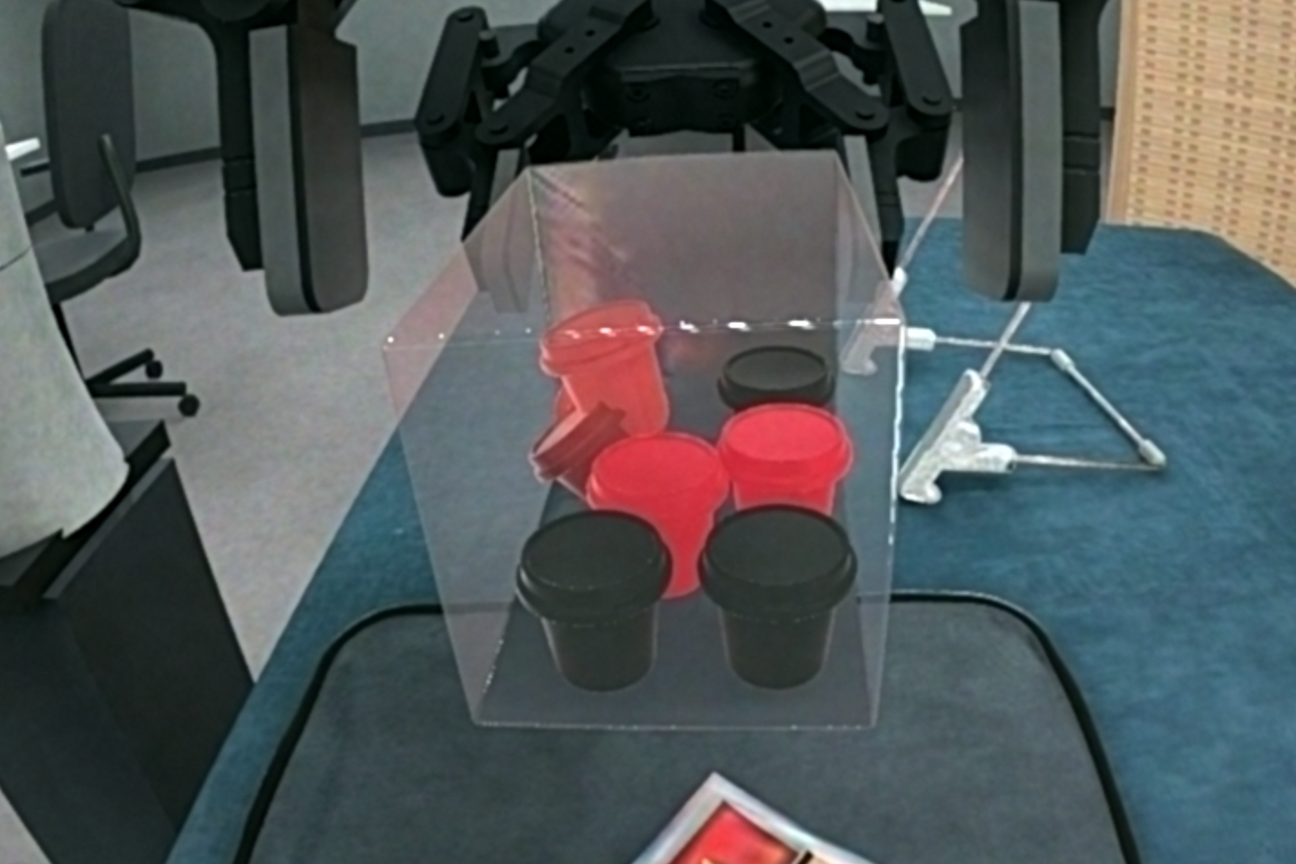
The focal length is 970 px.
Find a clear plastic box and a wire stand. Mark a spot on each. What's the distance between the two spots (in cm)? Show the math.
Clear plastic box: pixel (729, 384), depth: about 13.4 cm
Wire stand: pixel (943, 441), depth: about 42.4 cm
Difference across the image: about 13.7 cm
Depth difference = 42.4 - 13.4 = 29.0 cm
Straight-line distance = sqrt(difference across the image^2 + depth difference^2) = sqrt(13.7^2 + 29.0^2) = 32.1 cm
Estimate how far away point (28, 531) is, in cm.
43.8
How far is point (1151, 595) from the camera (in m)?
0.368
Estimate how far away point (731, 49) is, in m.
0.237
